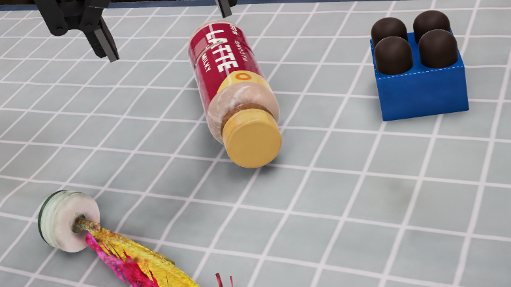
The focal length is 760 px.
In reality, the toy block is 61 mm wide.
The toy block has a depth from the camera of 540 mm.
